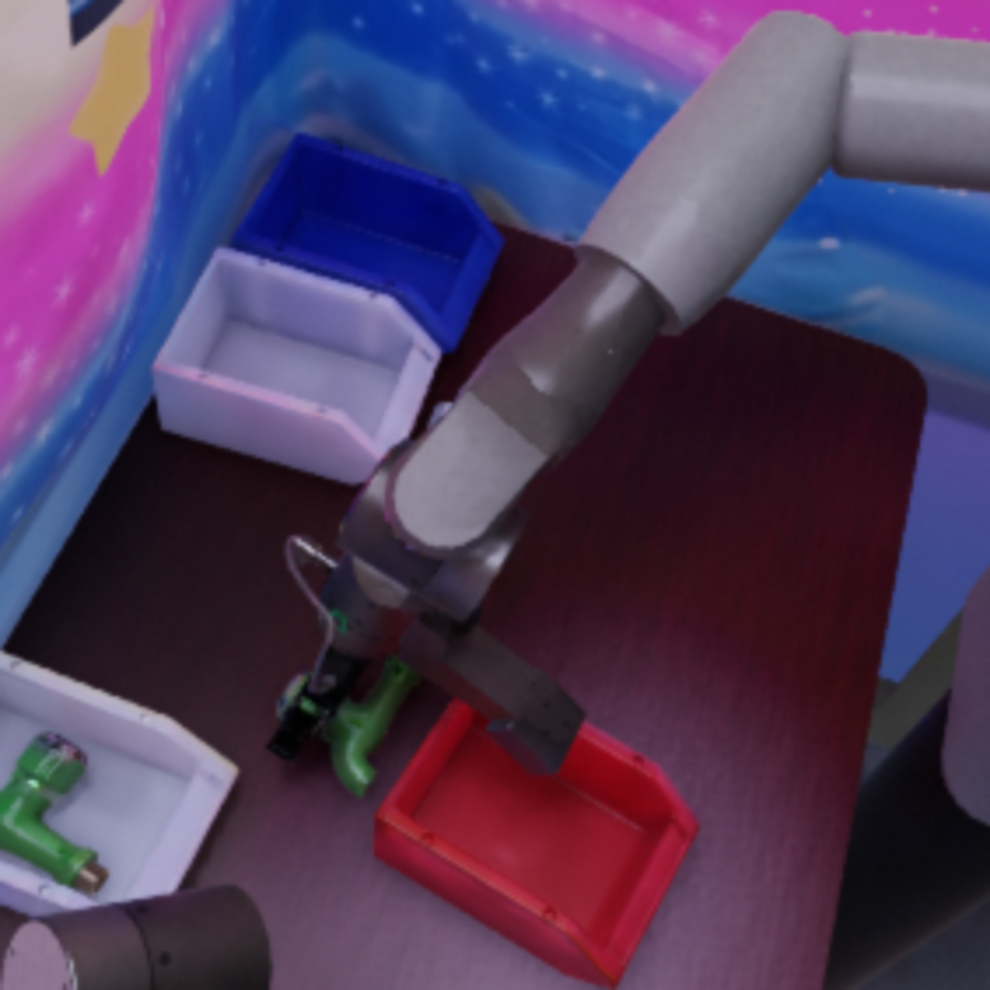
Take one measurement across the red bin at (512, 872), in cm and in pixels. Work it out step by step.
Physical size ≈ 18.3 cm
Opposite edges: (416, 752), (661, 899)
Size in pixels = √((661 - 416)² + (899 - 752)²) = 286 px
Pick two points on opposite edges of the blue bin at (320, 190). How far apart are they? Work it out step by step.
Physical size ≈ 18.8 cm
Opposite edges: (270, 179), (485, 285)
Size in pixels = √((485 - 270)² + (285 - 179)²) = 240 px
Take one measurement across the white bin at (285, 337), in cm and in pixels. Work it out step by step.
Physical size ≈ 18.5 cm
Opposite edges: (172, 332), (419, 405)
Size in pixels = √((419 - 172)² + (405 - 332)²) = 258 px
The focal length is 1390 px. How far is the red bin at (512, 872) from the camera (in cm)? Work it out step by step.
Depth = focal length · physical size / size in pixels = 1390 · 18.3 / 286 = 88.9 cm
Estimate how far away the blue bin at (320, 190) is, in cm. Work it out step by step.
Depth = focal length · physical size / size in pixels = 1390 · 18.8 / 240 = 108.9 cm
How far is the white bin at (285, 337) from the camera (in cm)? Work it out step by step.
Depth = focal length · physical size / size in pixels = 1390 · 18.5 / 258 = 99.7 cm
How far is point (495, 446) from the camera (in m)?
0.68
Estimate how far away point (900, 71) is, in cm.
76.5
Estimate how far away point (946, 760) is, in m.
0.85
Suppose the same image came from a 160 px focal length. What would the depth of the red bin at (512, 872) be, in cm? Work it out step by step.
Depth = focal length · physical size / size in pixels = 160 · 18.3 / 286 = 10.2 cm
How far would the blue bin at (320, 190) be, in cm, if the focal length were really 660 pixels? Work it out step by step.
Depth = focal length · physical size / size in pixels = 660 · 18.8 / 240 = 51.7 cm
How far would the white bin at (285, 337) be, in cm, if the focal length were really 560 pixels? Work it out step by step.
Depth = focal length · physical size / size in pixels = 560 · 18.5 / 258 = 40.2 cm
